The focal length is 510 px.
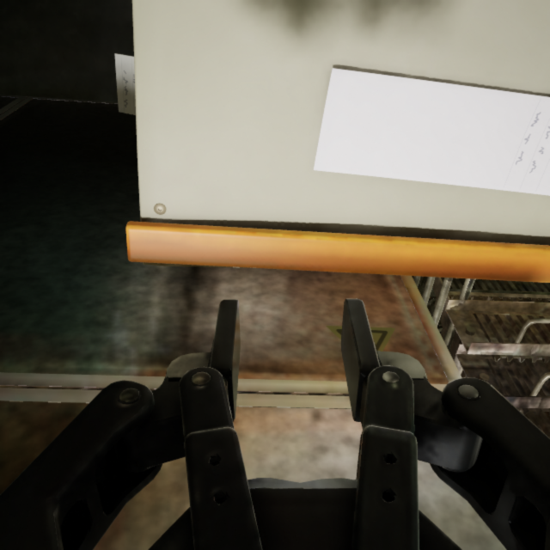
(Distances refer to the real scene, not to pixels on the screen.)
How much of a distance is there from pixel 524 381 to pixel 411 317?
18.6cm

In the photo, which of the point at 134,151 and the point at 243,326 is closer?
the point at 243,326

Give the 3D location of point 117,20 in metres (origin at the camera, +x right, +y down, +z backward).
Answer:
(-0.318, -0.514, -1.037)

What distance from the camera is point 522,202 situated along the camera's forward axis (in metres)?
0.396

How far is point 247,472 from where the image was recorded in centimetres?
31.5

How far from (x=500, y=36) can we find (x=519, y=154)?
0.085m

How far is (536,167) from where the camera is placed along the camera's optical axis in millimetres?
380

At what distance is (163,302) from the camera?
0.459m

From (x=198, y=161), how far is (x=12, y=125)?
0.638 metres

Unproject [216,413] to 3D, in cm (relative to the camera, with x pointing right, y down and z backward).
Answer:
(-1.4, 3.3, -12.3)

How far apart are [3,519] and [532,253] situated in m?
0.400

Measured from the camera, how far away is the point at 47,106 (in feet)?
3.129

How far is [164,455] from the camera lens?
0.445 ft

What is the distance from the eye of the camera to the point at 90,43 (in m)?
1.057

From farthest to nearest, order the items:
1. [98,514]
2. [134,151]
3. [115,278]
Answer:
[134,151] > [115,278] > [98,514]

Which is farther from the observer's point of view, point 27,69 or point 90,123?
point 27,69

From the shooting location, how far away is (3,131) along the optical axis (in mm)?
817
